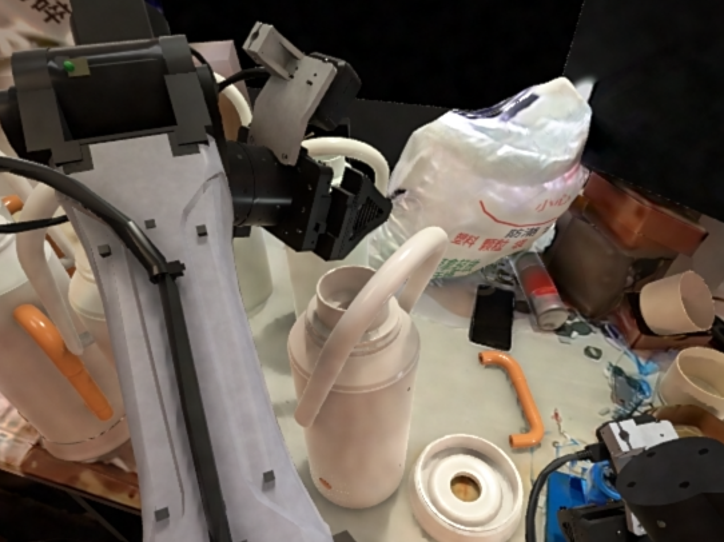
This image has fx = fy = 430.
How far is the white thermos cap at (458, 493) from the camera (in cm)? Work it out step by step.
Actual span ≈ 15.7 cm
Edges: (407, 493), (521, 493)
Apparent span = 521 − 407 = 114 px
Depth = focal length × actual span / apparent span = 430 × 15.7 / 114 = 59.2 cm
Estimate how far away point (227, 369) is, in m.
0.151
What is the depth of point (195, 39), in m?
1.758
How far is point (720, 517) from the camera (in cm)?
19.9
